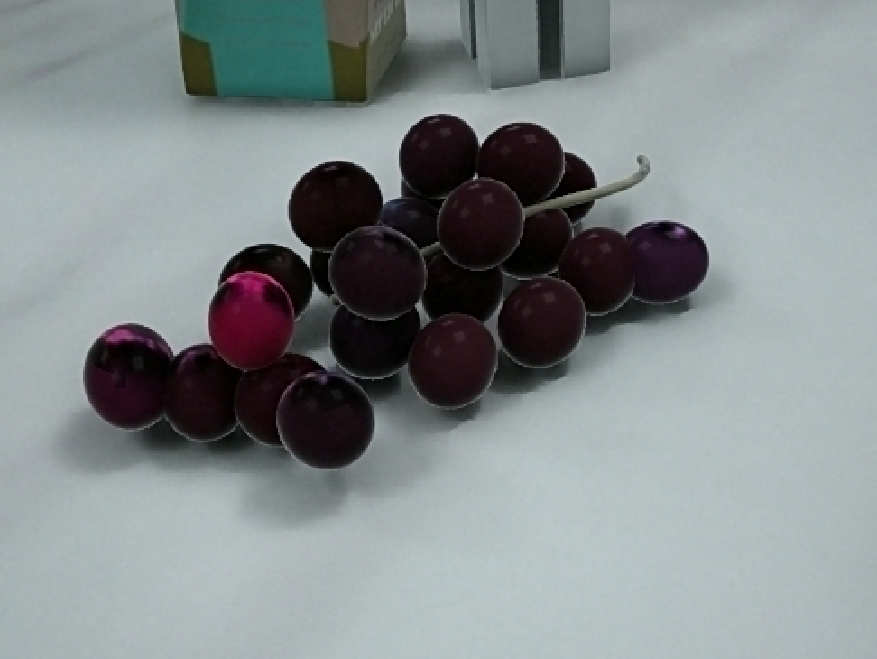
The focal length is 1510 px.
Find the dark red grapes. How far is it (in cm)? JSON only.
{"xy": [278, 390], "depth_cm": 29.4}
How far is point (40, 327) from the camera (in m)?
0.35
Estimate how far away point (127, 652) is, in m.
0.26
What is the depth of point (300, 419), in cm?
27.8
